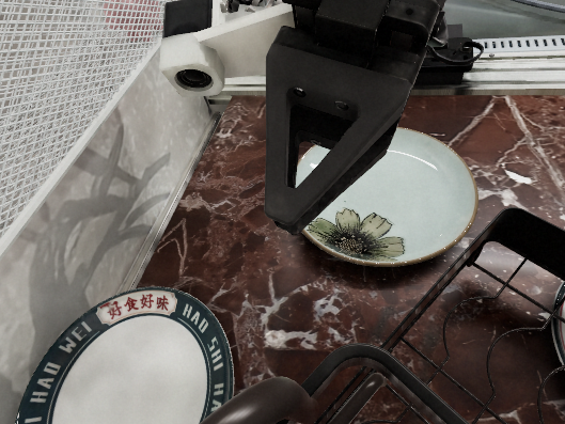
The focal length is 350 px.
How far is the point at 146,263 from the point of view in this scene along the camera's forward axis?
472 mm

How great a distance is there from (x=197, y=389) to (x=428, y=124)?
415 millimetres

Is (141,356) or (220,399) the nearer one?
(220,399)

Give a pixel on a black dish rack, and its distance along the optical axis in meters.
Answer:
(527,236), 0.285 meters

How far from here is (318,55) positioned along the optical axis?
0.517ft

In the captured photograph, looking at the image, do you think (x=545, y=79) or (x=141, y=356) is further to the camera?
(x=545, y=79)

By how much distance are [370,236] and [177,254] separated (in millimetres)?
221

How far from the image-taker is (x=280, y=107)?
16.3 cm

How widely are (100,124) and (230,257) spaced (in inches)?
7.85

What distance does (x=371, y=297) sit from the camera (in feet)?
1.12

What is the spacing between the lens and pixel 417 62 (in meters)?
0.15

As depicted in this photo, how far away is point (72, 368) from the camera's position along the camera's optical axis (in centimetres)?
33.6

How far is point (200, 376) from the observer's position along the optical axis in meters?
0.32

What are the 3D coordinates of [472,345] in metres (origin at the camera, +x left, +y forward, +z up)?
(-0.162, 0.301, -0.114)

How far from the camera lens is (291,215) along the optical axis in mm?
162

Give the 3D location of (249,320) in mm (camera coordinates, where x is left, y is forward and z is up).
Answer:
(33, 347, -109)

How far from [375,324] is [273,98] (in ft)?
0.80

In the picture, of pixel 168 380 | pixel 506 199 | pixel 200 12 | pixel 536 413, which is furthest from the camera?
pixel 506 199
